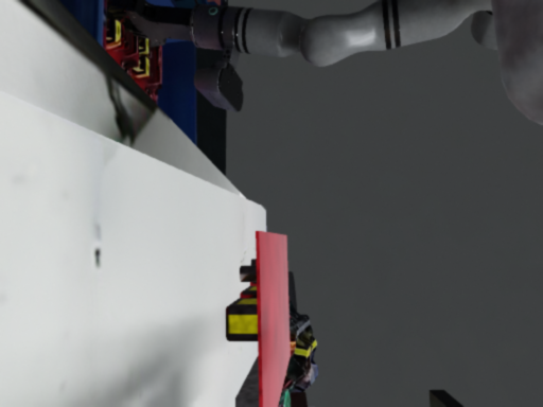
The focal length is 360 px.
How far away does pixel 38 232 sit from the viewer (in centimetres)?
8.6

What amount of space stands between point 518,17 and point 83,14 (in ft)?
1.63

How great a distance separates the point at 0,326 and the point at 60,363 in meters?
0.02

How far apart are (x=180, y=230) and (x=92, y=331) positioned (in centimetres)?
7.5

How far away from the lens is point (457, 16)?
39.6 cm

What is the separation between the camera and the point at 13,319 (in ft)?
0.26

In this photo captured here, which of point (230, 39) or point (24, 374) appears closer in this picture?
point (24, 374)

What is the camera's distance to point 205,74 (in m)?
0.46

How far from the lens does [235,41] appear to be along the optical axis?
481 millimetres

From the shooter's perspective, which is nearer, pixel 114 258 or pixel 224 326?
pixel 114 258

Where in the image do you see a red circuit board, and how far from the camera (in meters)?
(272, 308), 0.245 meters

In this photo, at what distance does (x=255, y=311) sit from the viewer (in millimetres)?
242

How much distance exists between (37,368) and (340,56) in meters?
0.44

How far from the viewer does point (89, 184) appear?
10.6 cm

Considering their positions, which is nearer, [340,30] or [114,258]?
[114,258]

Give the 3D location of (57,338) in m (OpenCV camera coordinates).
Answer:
(-0.054, 0.034, 0.091)

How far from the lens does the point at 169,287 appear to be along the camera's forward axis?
0.16 metres

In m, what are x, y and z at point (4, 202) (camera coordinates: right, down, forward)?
(-0.057, 0.000, 0.077)
